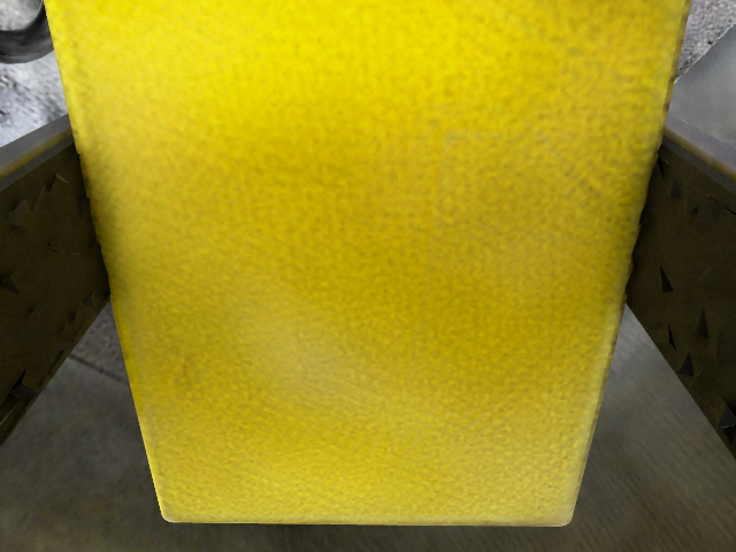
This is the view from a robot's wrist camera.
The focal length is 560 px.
how far away is point column 101, row 343 from the camera in this shot
Use cm. Reply in plain English. -> About 16.7 centimetres.
Point column 357, row 63 is how far from the camera in cm? Reply in plain English. -> It's 6.5 centimetres away.
From where this photo was taken, how far away is point column 209, row 52 in cm? Reply in plain English. -> Its depth is about 6.5 centimetres.
Camera-to-point column 61, row 55 range in cm? Reply in plain English. -> About 6.5 centimetres from the camera.
How far from the camera would you say point column 278, row 8 is in cm? Reply in plain English. -> Approximately 6.3 centimetres.
Need depth of point column 199, row 43 from the camera. Use cm. Reply in plain English. -> Roughly 6.4 centimetres.
What distance separates point column 357, row 63 from point column 61, row 55 in cm? Reply in plain English. -> approx 3.5 centimetres
